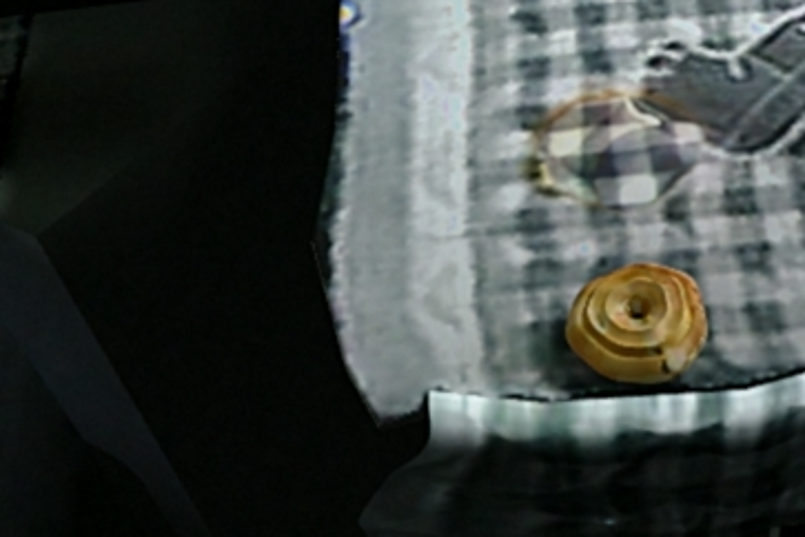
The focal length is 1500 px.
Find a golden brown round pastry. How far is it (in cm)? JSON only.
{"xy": [630, 327], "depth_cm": 40.9}
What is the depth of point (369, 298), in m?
0.44
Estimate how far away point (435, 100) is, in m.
0.48
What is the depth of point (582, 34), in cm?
48.4
